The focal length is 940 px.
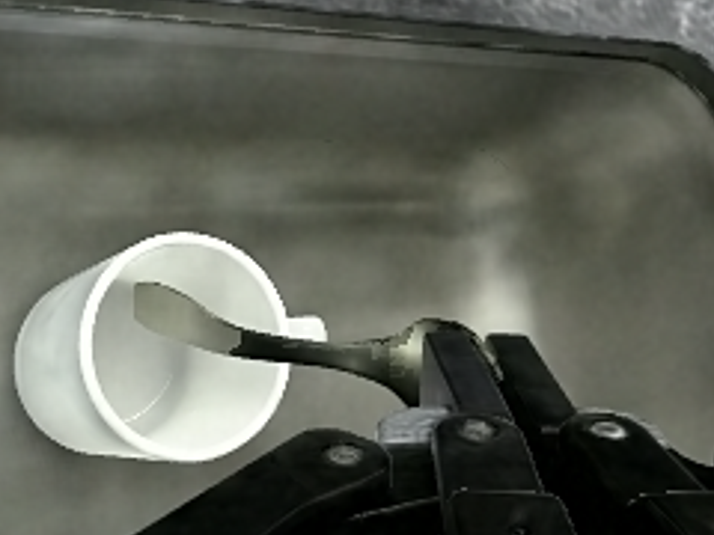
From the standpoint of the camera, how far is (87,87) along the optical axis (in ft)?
0.92

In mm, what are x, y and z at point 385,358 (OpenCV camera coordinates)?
(6, 20, 207)

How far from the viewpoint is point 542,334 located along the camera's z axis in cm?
44.0

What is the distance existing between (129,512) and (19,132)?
14.7cm

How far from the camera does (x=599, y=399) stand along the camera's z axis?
16.37 inches

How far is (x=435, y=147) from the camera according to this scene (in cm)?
42.1

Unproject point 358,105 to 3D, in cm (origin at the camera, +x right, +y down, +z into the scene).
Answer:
(0.0, -5.9, 34.1)

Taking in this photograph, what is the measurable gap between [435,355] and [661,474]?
4.8 cm

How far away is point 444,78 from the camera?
1.067 ft

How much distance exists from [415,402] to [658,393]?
0.22m

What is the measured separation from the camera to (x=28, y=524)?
330 millimetres

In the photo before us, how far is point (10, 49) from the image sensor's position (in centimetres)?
24.1

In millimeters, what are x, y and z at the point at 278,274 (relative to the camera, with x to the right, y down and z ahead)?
(-34, 3, 398)

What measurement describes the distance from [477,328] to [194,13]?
249 mm

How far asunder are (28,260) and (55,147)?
0.145 feet

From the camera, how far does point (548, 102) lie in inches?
14.81

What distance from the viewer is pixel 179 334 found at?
0.26 meters

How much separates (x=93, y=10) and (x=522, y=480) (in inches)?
6.69
